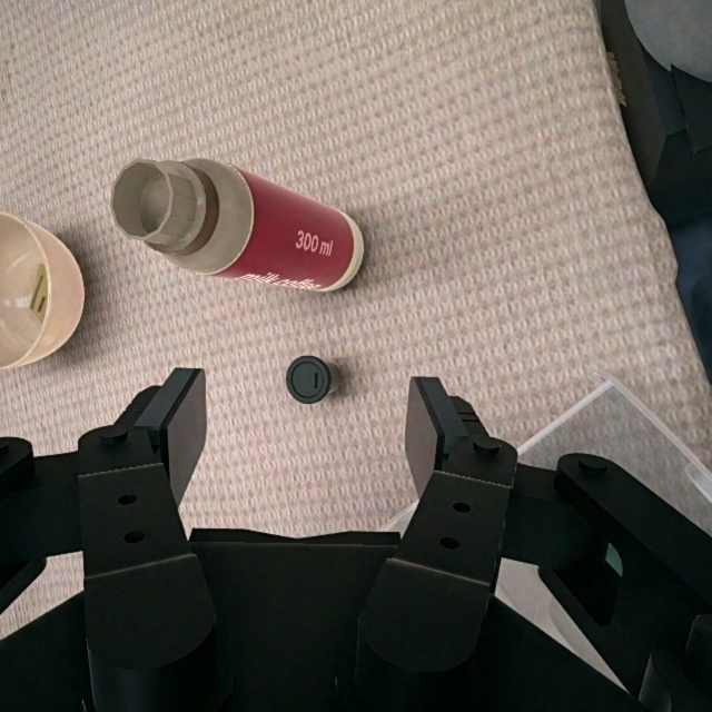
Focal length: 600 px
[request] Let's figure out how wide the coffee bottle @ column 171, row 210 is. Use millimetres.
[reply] 52 millimetres
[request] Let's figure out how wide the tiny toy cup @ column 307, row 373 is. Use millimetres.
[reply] 34 millimetres
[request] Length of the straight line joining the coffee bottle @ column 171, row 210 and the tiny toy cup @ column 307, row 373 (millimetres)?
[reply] 159 millimetres
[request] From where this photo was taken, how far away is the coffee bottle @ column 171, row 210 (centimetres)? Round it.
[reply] 24 centimetres
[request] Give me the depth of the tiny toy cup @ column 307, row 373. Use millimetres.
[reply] 374 millimetres
